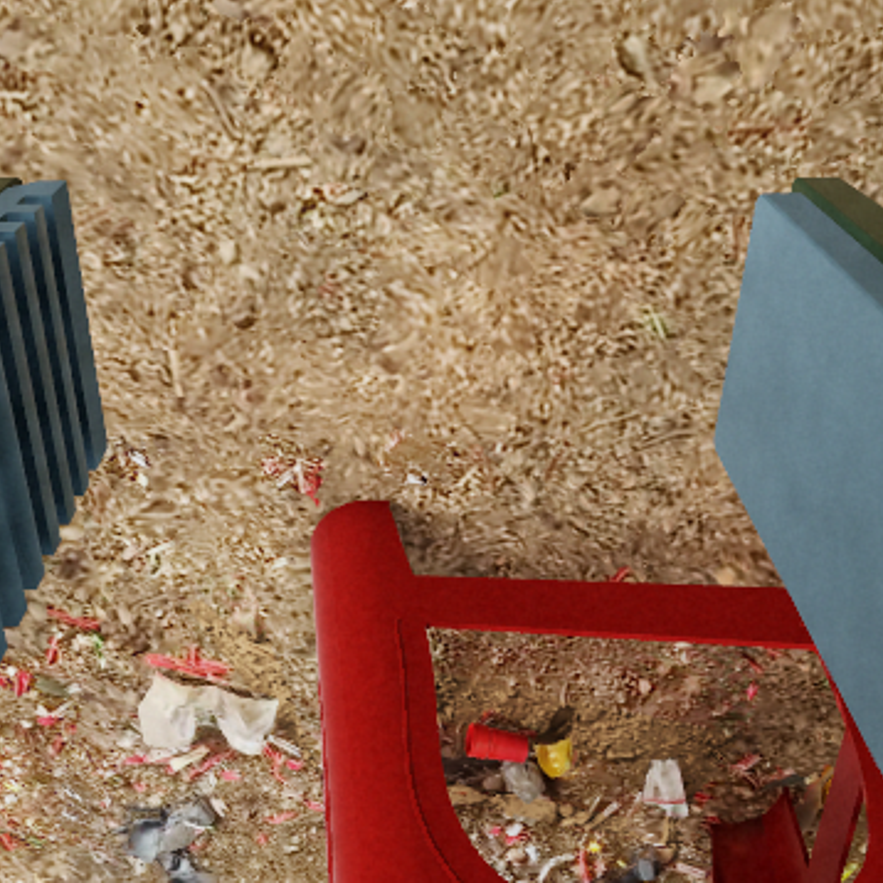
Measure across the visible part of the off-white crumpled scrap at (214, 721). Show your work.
Physical size ≈ 7.1 cm
Edges: (140, 705), (268, 734)
Apparent size = √((268 - 140)² + (734 - 705)²) = 131 px
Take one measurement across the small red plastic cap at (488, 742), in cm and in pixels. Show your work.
Physical size ≈ 3.4 cm
Edges: (466, 738), (527, 750)
Apparent size = √((527 - 466)² + (750 - 738)²) = 62 px
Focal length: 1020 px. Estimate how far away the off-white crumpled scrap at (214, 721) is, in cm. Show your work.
Depth = focal length × physical size / apparent size = 1020 × 7.1 / 131 = 55.3 cm
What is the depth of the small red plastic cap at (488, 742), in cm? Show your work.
Depth = focal length × physical size / apparent size = 1020 × 3.4 / 62 = 55.9 cm
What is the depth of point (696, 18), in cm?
37.7
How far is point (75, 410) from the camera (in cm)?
8.1
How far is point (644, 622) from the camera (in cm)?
41.3
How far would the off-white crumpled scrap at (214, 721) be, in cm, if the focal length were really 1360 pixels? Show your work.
Depth = focal length × physical size / apparent size = 1360 × 7.1 / 131 = 73.7 cm
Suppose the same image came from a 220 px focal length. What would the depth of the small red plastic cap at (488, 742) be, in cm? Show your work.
Depth = focal length × physical size / apparent size = 220 × 3.4 / 62 = 12.1 cm
